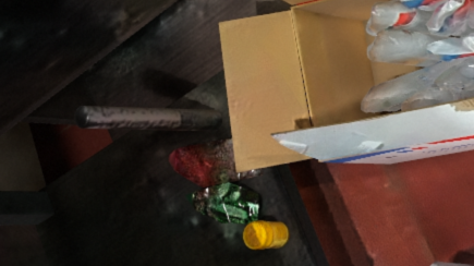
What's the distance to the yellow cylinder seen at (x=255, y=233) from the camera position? 2.56m
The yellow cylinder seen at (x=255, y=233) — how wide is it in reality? 0.04m
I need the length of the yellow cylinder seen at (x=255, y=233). 0.08m
